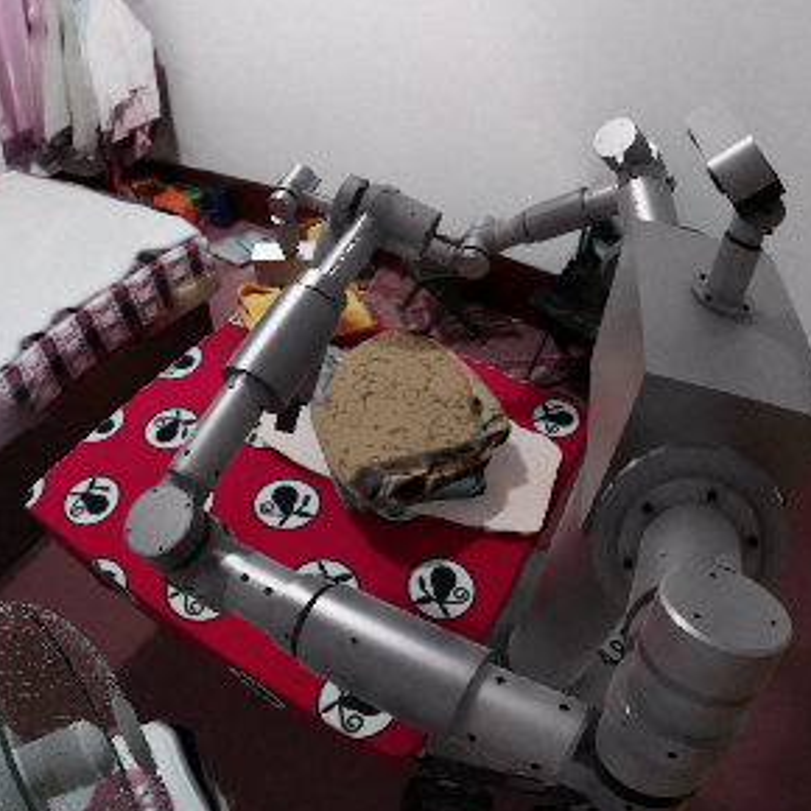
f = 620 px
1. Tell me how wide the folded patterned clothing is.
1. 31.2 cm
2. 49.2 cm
1
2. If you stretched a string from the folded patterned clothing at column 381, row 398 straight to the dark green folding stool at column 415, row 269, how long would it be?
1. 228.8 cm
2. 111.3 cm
2
